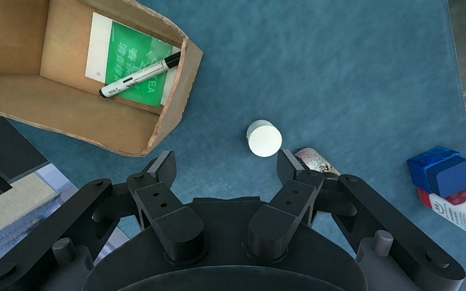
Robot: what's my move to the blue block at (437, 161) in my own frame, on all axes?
right 0.378 m, down 0.085 m and forward 0.169 m
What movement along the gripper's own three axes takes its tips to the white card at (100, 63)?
left 0.195 m, up 0.078 m and forward 0.194 m
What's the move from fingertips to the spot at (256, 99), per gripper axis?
right 0.052 m, up 0.022 m and forward 0.203 m
